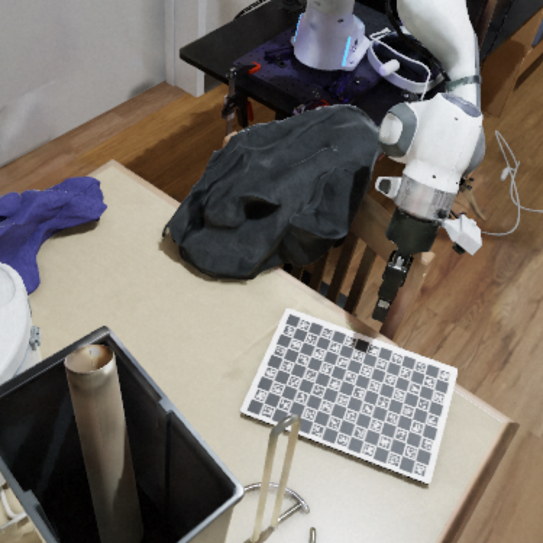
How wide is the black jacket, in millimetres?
Roughly 269mm.
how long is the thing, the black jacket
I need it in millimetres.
Roughly 377mm.
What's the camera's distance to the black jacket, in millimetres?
Roughly 1154mm.
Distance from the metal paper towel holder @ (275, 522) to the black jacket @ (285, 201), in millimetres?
Roughly 502mm.
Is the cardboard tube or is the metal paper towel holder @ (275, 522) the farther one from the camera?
The metal paper towel holder.
